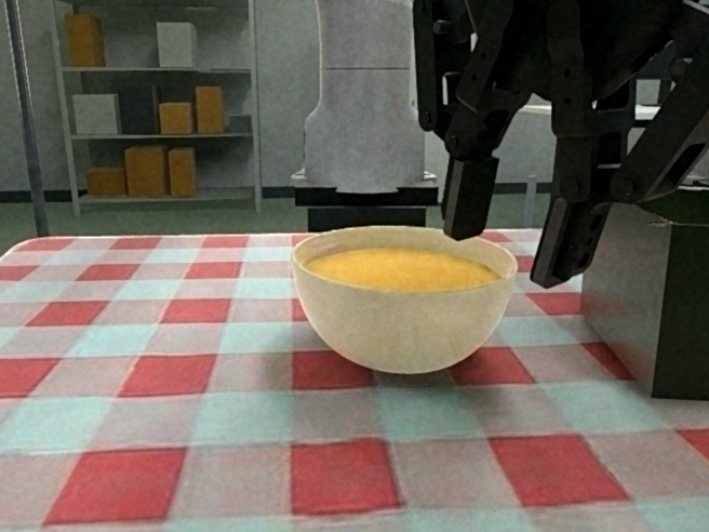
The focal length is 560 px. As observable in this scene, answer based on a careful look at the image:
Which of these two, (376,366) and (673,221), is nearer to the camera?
(376,366)

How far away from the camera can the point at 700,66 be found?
0.164 meters

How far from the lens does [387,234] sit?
34.9 centimetres

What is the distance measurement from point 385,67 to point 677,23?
1.593 ft

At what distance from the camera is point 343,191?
0.659 metres

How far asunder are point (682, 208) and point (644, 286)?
0.100m

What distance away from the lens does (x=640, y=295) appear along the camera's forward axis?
10.93 inches

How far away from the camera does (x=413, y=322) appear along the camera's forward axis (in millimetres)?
246

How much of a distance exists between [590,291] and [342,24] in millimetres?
423

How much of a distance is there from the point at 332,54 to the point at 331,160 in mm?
121

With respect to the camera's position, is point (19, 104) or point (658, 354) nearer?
point (658, 354)

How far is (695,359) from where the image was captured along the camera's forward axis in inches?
10.31

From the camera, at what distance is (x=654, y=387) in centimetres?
26.8

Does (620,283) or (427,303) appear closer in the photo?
(427,303)

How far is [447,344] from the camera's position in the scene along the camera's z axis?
0.257 metres

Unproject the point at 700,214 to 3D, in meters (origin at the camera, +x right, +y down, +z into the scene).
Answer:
(0.204, -0.031, 0.342)

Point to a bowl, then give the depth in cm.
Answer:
(447, 315), 24.7 cm

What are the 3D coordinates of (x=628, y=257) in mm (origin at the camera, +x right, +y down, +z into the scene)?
(138, -5, 290)
